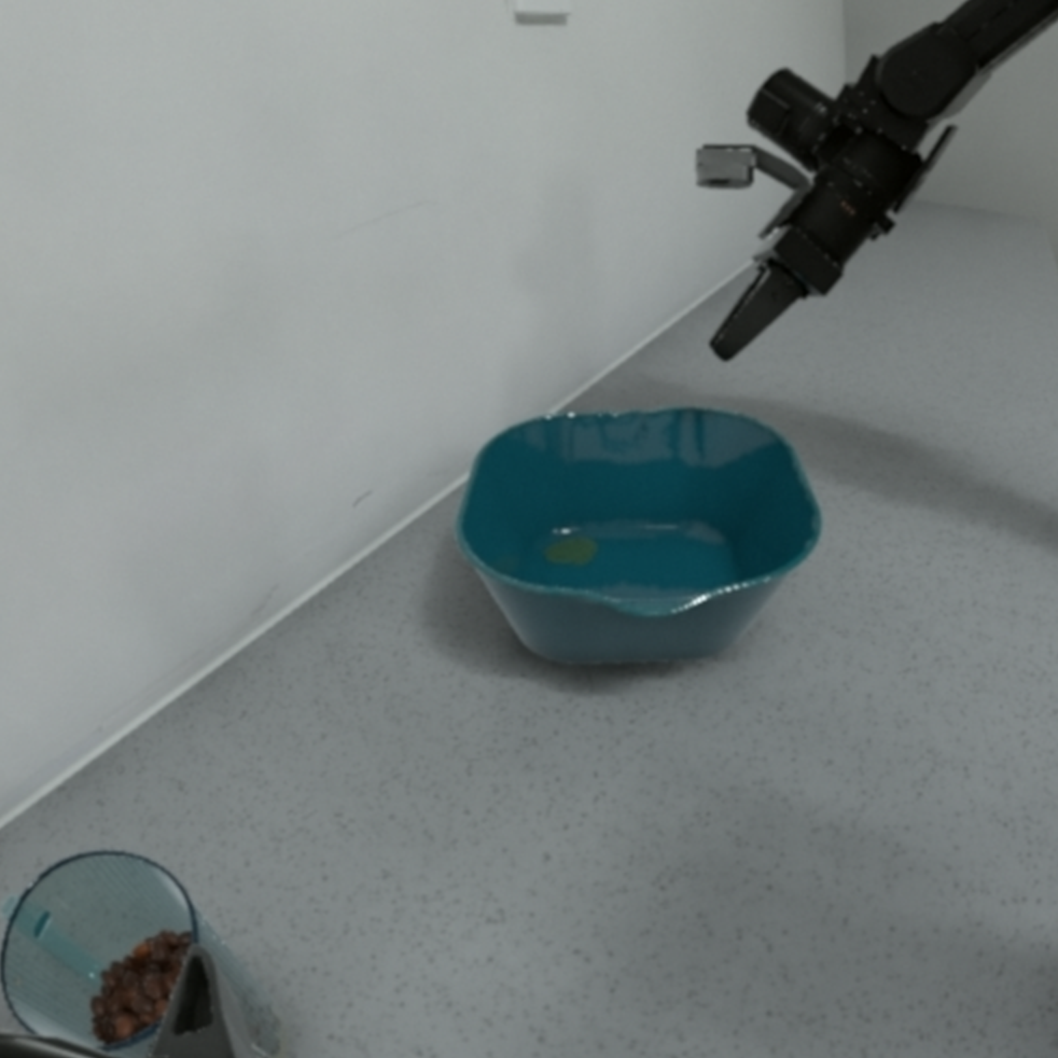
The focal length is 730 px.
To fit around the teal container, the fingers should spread 21.7 cm.
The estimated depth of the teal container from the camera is 55.2 cm.
